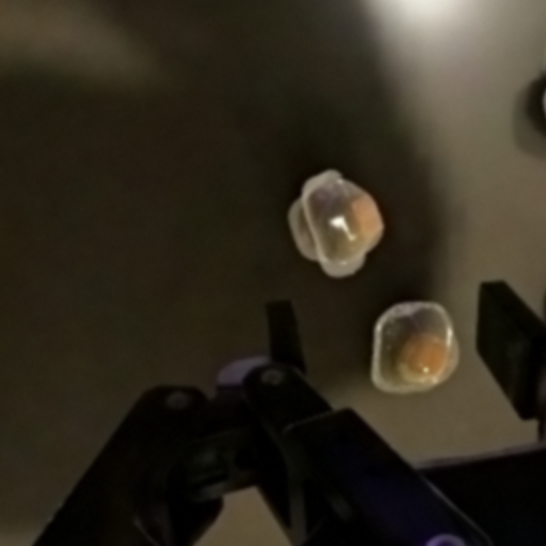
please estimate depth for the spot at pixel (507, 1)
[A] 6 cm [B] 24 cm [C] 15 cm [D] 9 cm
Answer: [B] 24 cm
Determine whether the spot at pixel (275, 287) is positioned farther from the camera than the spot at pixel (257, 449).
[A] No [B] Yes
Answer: [B] Yes
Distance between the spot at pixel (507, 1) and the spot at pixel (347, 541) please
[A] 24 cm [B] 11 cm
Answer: [A] 24 cm
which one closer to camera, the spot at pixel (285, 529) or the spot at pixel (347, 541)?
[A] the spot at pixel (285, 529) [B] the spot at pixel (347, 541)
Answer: [B] the spot at pixel (347, 541)
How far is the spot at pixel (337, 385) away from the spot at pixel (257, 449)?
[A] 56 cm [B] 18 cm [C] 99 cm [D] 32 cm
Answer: [B] 18 cm
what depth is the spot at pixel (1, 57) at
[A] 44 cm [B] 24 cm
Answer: [B] 24 cm
